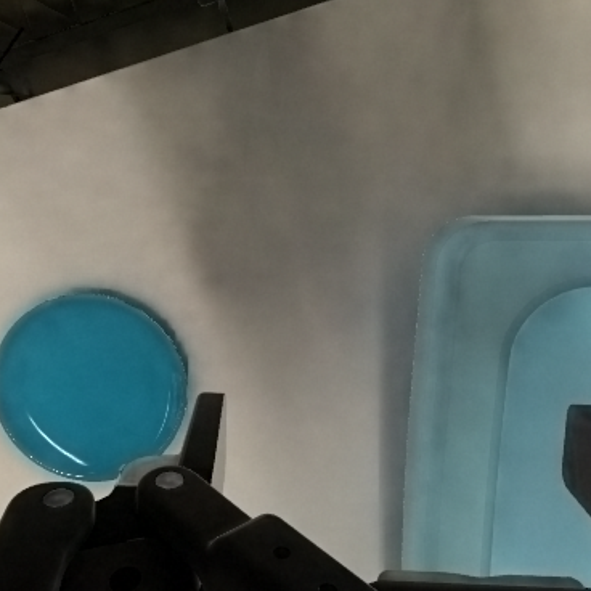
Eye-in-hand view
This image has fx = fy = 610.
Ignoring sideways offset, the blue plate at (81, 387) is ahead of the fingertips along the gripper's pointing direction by 5.3 in.
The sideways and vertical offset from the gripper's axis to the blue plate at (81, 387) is 5.0 in to the left and 2.2 in down.
